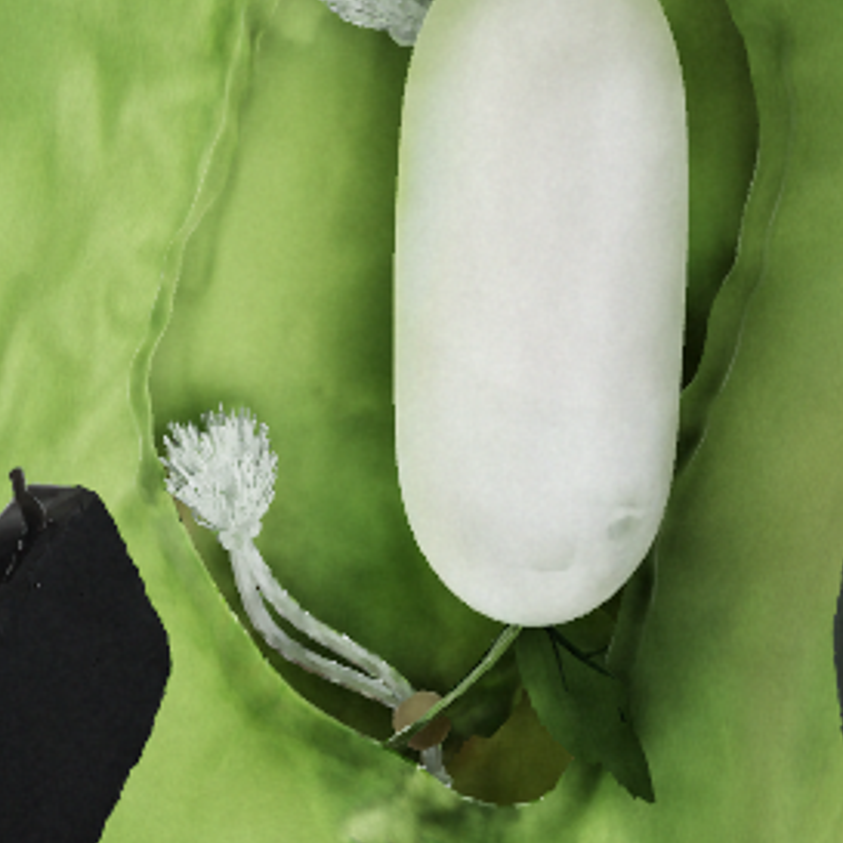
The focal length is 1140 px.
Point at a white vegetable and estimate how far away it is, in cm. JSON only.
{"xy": [486, 220], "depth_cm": 18.1}
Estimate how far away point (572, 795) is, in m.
0.234
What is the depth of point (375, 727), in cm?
26.0
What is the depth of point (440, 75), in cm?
18.3
